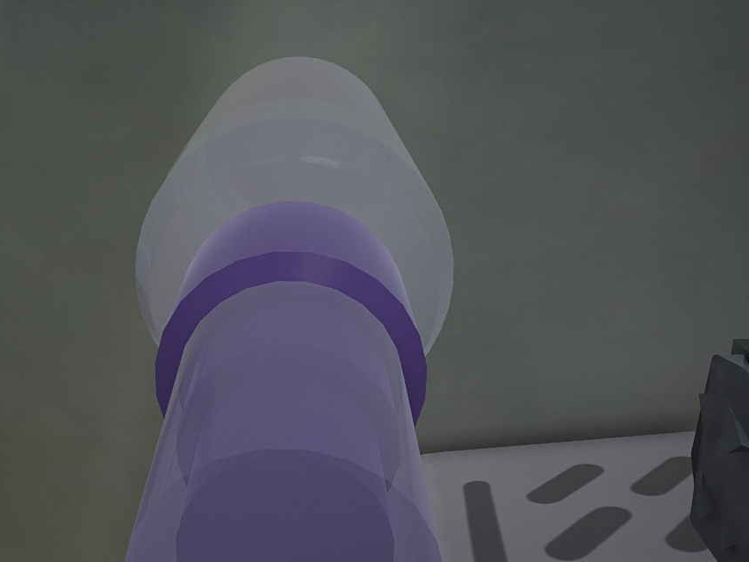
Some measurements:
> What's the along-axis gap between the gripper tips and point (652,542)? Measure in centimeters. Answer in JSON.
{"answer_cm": 7.6}
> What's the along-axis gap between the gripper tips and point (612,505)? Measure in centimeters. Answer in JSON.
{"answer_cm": 9.0}
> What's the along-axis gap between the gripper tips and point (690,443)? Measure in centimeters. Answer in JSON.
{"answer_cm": 11.7}
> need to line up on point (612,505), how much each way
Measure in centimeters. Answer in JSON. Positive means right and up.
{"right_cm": 6.0, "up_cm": -6.2}
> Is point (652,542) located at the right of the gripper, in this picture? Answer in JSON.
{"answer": true}
